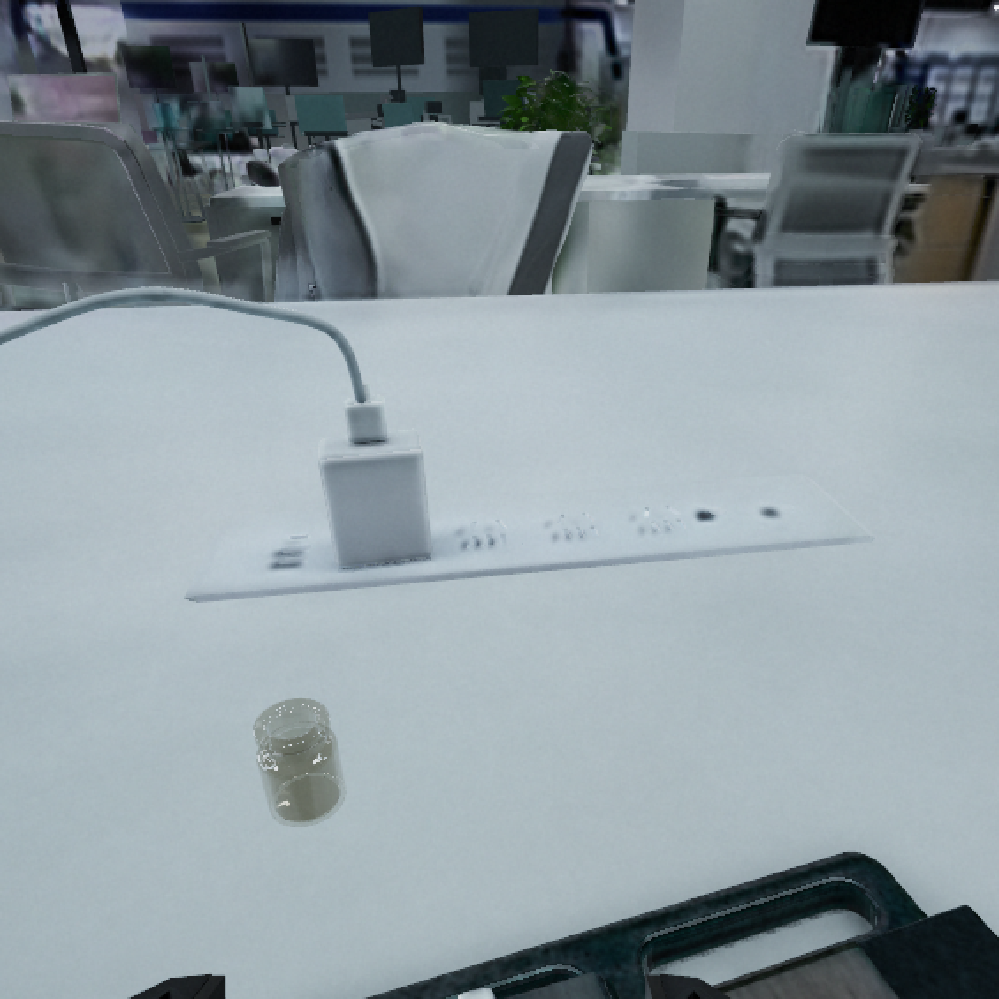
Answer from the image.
To fit around the white power adapter, the fingers should spread 0.041 m.
Looking through the camera, the white power adapter is about 0.317 m away.
The distance from the camera to the white charger cable located at <373, 419> is 0.300 m.
